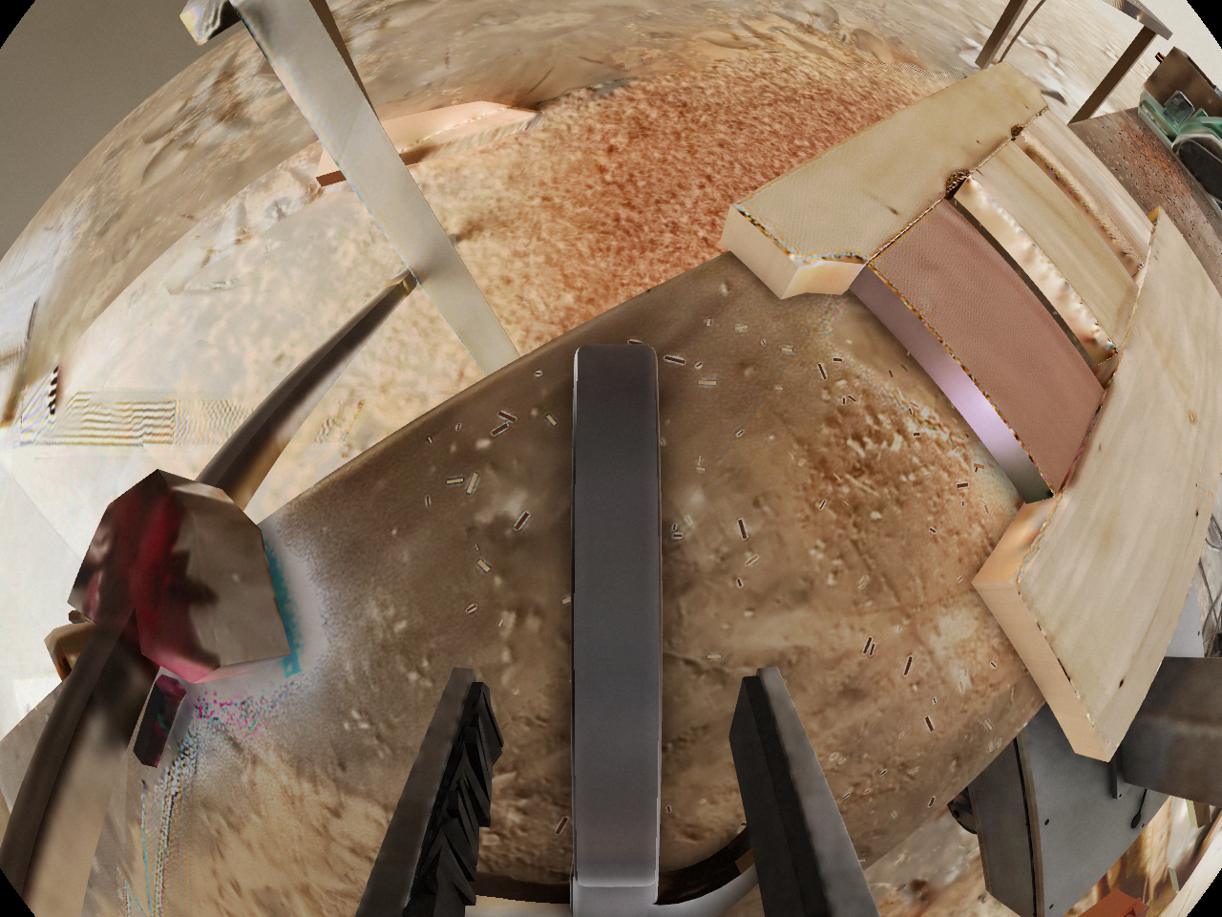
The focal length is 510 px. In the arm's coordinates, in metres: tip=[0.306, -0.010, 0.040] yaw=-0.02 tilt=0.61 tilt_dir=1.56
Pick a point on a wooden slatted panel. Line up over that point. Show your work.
Wooden slatted panel: pixel (1094, 252)
Where the gripper would land: (614, 655)
Error right in the picture ≈ 0.322 m
Error up in the picture ≈ 0.209 m
Picture right, in the arm's axes = (cos(yaw), sin(yaw)) = (cos(-0.02), sin(-0.02)) = (1.000, -0.020)
Picture up, in the arm's axes = (-sin(yaw), cos(yaw)) = (0.020, 1.000)
Move = error right × picture right + error up × picture up = 0.322 × (1.000, -0.020) + 0.209 × (0.020, 1.000) = (0.326, 0.203) m
Goal = tip + move = (0.306, -0.010) + (0.326, 0.203) = (0.632, 0.193) m
Length of the move = √(0.326² + 0.203²) = 0.384 m
Lined up already (within 0.02 m)? 0.384 ≥ 0.02, so no
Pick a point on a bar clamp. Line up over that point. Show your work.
Bar clamp: pixel (207, 590)
Where the gripper would land: (614, 655)
Error right in the picture ≈ -0.144 m
Error up in the picture ≈ 0.011 m
Picture right, in the arm's axes = (cos(yaw), sin(yaw)) = (cos(-0.02), sin(-0.02)) = (1.000, -0.020)
Picture up, in the arm's axes = (-sin(yaw), cos(yaw)) = (0.020, 1.000)
Move = error right × picture right + error up × picture up = -0.144 × (1.000, -0.020) + 0.011 × (0.020, 1.000) = (-0.144, 0.014) m
Goal = tip + move = (0.306, -0.010) + (-0.144, 0.014) = (0.162, 0.004) m
Length of the move = √((-0.144)² + 0.014²) = 0.145 m
Lined up already (within 0.02 m)? 0.145 ≥ 0.02, so no
